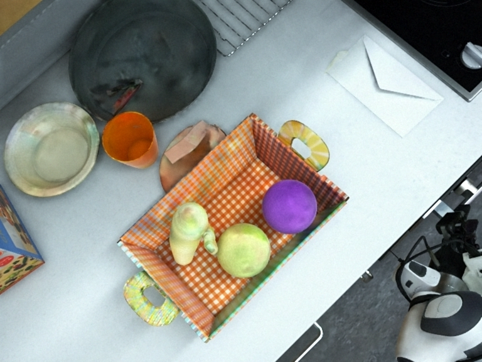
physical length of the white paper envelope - 16.9 centimetres
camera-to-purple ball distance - 71.3 centimetres
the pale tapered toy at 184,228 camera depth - 69.1 centimetres
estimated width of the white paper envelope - 9.1 centimetres
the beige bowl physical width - 15.9 centimetres
